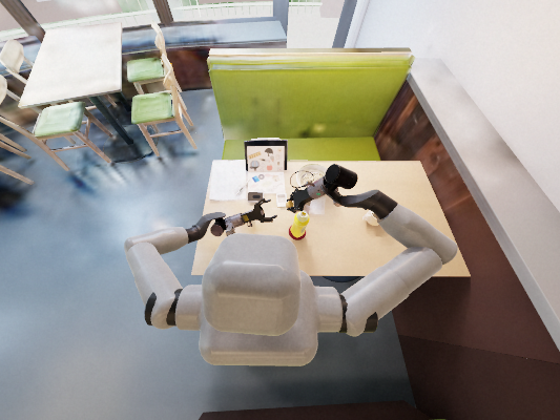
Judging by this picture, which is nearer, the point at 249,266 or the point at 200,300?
the point at 249,266

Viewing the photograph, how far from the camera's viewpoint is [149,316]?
1.426ft

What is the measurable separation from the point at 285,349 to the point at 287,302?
0.199m

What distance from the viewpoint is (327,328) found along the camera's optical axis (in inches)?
17.70

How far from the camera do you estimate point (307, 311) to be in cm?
43.1

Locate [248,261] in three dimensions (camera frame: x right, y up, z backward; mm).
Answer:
(-46, -76, -285)

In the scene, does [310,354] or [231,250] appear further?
[310,354]

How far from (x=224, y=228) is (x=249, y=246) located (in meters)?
0.581

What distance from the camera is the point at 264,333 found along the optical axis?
27.9 centimetres

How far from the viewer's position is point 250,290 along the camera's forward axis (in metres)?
0.263

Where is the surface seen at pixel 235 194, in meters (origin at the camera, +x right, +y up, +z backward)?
(-0.252, 0.087, -1.113)

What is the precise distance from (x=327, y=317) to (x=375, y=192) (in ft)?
1.142

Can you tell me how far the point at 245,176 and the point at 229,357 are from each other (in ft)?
3.091

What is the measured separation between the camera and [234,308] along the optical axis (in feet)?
0.872

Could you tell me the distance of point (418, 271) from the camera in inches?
19.52

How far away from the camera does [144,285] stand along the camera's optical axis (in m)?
0.487

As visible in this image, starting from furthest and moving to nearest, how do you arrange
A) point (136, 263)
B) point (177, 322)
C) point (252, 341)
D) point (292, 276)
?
point (136, 263) > point (177, 322) > point (252, 341) > point (292, 276)
